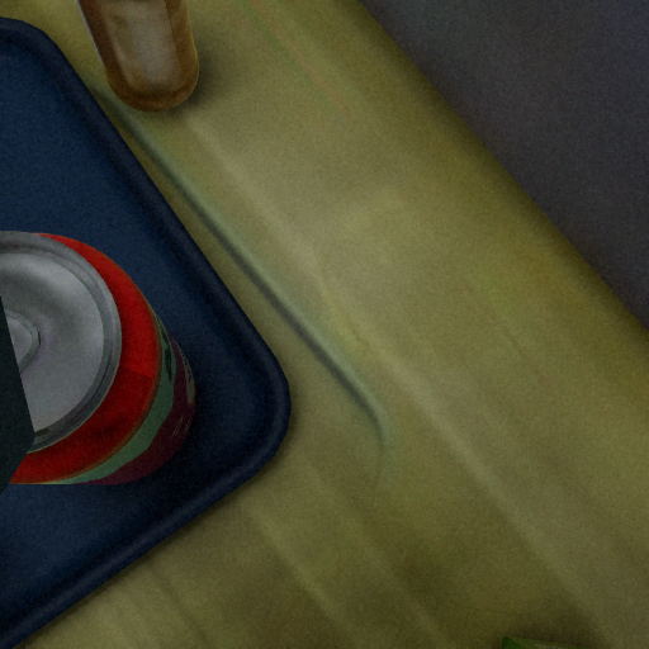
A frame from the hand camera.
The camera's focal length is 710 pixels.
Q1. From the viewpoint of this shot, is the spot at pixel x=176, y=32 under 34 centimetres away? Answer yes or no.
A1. yes

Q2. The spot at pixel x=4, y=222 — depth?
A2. 27.6 centimetres

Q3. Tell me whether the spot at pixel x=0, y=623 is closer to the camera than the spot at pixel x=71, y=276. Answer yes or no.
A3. no

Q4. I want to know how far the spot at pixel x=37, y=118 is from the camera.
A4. 28.7 centimetres

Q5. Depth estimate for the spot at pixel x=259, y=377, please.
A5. 26.3 centimetres

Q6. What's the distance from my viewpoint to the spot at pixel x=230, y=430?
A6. 26.3 centimetres

